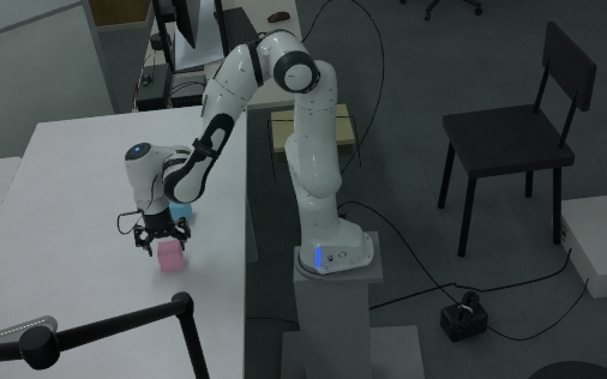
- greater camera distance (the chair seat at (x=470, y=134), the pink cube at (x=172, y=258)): The chair seat.
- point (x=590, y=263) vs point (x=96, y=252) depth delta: 0.66 meters.
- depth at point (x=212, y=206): 2.16 meters.
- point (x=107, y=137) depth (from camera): 2.55 meters.
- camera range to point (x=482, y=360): 2.53 meters.
